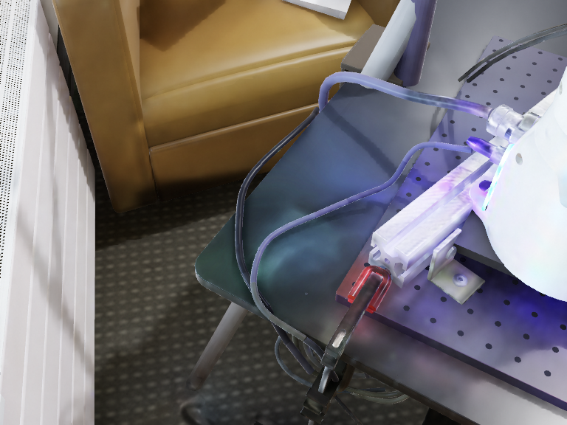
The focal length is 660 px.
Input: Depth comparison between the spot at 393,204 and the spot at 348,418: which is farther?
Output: spot at 348,418
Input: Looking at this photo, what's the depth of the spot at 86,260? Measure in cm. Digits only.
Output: 125
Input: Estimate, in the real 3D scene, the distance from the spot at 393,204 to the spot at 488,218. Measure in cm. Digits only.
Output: 11
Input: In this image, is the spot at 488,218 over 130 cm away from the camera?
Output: no
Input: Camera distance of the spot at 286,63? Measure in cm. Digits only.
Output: 136
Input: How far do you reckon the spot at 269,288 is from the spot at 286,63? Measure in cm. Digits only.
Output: 84
